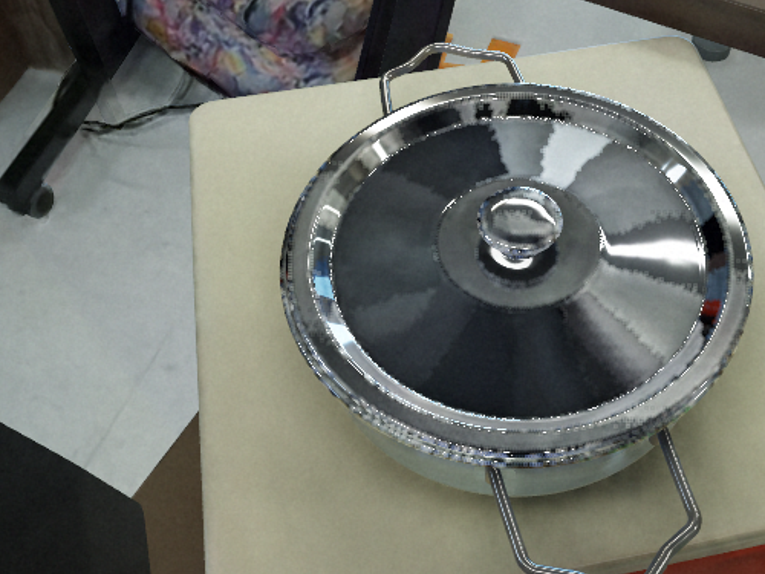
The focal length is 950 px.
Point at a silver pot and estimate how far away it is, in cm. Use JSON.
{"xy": [585, 466], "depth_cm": 18.6}
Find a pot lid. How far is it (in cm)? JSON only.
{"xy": [450, 268], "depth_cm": 19.5}
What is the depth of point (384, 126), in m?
0.22
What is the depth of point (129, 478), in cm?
108.4
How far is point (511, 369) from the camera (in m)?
0.18
